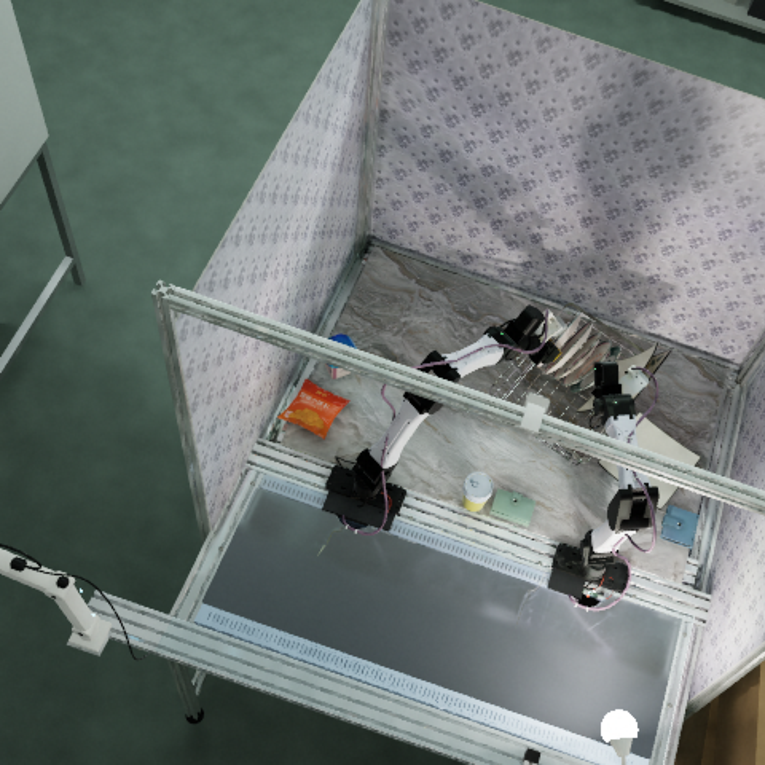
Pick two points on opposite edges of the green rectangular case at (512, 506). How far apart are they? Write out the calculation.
Actual size ≈ 10.4 cm
Opposite edges: (494, 500), (532, 513)
Size in pixels = √((532 − 494)² + (513 − 500)²) = 40 px
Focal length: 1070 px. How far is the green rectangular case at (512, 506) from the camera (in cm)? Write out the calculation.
Distance = focal length × actual size ÷ size in pixels = 1070 × 10.4 ÷ 40 = 278.2 cm
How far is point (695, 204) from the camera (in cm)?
270.0
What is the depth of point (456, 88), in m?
2.611
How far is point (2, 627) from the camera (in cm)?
318.1
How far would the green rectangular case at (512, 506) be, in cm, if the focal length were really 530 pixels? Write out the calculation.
Distance = focal length × actual size ÷ size in pixels = 530 × 10.4 ÷ 40 = 137.8 cm
